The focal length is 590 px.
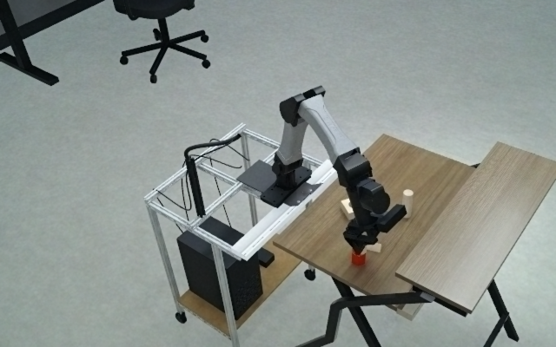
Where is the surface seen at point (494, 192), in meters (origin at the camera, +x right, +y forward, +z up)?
(0.606, 1.650, -0.052)

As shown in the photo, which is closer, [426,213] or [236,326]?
[426,213]

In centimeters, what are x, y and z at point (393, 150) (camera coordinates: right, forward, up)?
(39.9, 202.8, 7.9)

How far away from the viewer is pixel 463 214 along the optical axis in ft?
5.223

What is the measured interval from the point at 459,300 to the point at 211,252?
94.3 cm

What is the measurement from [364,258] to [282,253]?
82.6 centimetres

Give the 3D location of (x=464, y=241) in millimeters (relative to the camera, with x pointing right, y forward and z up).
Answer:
(480, 1519, -176)

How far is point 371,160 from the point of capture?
1994mm

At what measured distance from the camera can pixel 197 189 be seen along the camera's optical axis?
1.797 meters

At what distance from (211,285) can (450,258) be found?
0.975 m

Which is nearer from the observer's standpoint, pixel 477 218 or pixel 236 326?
pixel 477 218

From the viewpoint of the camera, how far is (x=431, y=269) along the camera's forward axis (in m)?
1.458

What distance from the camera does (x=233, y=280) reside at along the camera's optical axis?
2059 millimetres

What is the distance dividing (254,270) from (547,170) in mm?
1040

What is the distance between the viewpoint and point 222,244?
1.804 metres

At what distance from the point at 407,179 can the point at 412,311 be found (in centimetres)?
52.1

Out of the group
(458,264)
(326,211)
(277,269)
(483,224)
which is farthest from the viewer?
(277,269)

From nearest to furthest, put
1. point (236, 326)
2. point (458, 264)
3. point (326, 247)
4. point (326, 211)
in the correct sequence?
point (458, 264), point (326, 247), point (326, 211), point (236, 326)

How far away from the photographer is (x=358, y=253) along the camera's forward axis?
1592mm

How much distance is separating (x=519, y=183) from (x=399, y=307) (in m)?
0.506

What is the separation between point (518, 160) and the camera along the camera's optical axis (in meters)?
1.743

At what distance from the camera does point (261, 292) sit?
2.267m

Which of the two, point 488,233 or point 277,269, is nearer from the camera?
point 488,233
